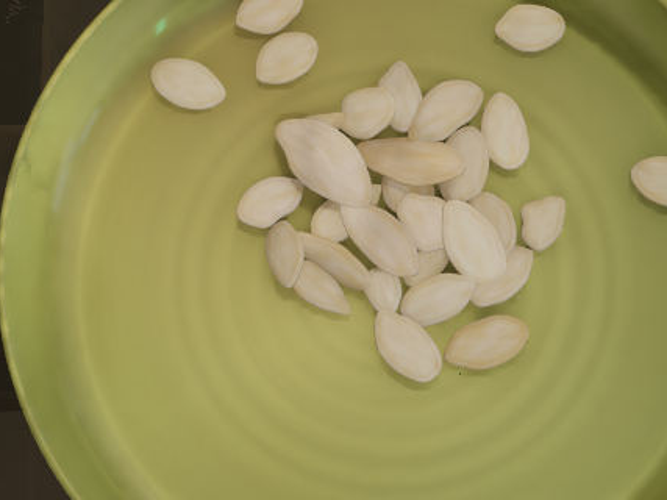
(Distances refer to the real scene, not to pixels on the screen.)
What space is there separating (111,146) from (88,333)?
4.7cm

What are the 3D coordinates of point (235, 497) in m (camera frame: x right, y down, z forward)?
(-0.023, 0.058, 0.589)

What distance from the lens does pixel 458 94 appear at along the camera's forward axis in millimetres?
610

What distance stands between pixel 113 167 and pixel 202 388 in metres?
0.060

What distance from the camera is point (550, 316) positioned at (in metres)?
0.598

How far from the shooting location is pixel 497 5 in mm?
619

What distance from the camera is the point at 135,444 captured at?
1.945 ft

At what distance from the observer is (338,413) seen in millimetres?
593

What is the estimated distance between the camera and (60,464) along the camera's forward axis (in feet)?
1.883

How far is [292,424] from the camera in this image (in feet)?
1.945

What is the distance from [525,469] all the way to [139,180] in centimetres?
11.7

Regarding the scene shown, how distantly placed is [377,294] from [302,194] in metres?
0.031

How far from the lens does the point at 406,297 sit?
23.53 inches

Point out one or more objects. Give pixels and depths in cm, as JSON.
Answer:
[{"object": "pumpkin seed", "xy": [508, 152], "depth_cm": 60.6}]

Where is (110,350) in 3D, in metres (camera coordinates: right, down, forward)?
(-0.054, 0.024, 0.599)
